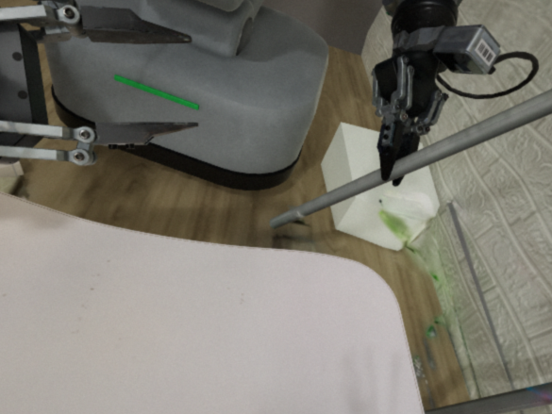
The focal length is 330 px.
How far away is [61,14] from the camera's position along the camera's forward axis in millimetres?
180

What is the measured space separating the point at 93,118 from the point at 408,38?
59.6cm

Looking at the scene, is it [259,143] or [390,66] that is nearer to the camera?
[390,66]

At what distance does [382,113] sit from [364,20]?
1.530m

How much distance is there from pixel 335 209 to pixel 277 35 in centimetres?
44.8

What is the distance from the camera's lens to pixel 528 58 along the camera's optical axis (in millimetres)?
374

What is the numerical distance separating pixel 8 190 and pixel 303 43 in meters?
0.711

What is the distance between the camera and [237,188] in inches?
28.12

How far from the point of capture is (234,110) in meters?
0.598

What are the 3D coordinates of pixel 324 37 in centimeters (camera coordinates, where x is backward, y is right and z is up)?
(-166.9, 24.0, 85.2)

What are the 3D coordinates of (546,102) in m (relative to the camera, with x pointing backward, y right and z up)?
(-0.245, 0.198, 0.077)

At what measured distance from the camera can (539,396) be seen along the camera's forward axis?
0.395 metres

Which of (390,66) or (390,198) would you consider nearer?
(390,66)

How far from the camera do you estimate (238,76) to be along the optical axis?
0.616 meters

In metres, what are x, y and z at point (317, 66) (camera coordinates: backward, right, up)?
(-0.781, 0.097, 0.330)

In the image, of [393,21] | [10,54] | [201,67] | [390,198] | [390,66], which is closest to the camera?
[10,54]

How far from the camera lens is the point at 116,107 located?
2.082ft

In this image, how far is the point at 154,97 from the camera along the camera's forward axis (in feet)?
1.981

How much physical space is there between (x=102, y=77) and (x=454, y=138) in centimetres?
58.9

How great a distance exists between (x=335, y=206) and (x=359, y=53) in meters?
1.227

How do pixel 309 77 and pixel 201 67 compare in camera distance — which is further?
pixel 309 77

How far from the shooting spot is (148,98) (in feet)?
1.993

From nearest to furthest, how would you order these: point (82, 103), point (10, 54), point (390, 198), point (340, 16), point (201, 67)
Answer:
point (10, 54), point (201, 67), point (82, 103), point (390, 198), point (340, 16)
